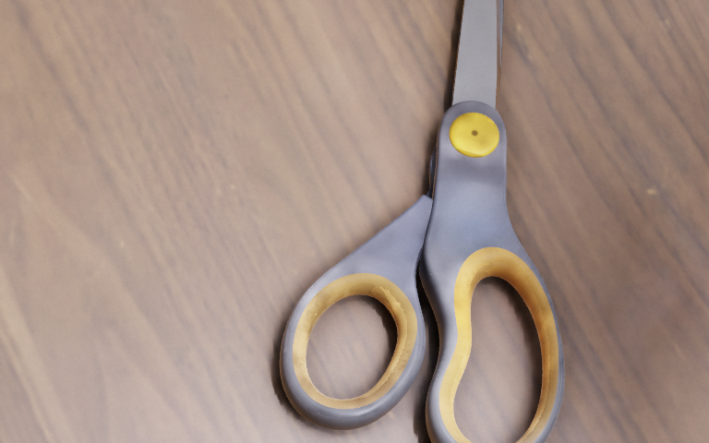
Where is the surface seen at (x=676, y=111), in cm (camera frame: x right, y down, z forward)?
(10.5, -3.6, 70.8)

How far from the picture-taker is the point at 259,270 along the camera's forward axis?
66.0 cm

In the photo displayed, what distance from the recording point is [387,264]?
655mm

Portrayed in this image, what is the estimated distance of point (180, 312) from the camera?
25.60 inches

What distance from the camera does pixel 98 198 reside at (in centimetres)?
66.1

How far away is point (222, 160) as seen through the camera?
0.674 metres

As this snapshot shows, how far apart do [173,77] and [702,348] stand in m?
0.185

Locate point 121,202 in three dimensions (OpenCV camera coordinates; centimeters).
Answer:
(-7.1, -0.6, 66.2)

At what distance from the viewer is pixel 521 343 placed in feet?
2.180

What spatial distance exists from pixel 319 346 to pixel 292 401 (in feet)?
0.076

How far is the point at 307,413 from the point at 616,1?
0.609 feet

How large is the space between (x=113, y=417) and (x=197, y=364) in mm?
30

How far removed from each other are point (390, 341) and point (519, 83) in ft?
0.334

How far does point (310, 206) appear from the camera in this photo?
67.2cm

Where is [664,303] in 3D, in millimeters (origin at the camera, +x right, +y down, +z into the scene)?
(97, 26, 678)

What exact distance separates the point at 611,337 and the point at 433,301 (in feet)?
0.191

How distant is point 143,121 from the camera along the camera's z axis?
675 millimetres

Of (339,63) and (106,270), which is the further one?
(339,63)

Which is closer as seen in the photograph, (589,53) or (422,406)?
(422,406)

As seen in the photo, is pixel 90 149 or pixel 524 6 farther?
pixel 524 6

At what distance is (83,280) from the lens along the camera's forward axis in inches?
25.57
